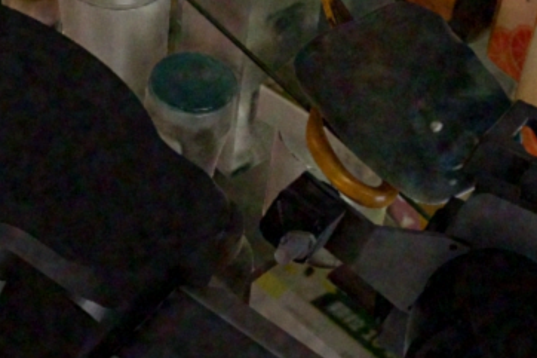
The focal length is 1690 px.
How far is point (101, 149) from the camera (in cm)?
45.8
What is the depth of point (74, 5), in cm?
125.8
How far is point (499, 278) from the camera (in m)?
0.688
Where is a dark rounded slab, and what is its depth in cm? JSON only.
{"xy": [426, 135], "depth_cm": 98.7}
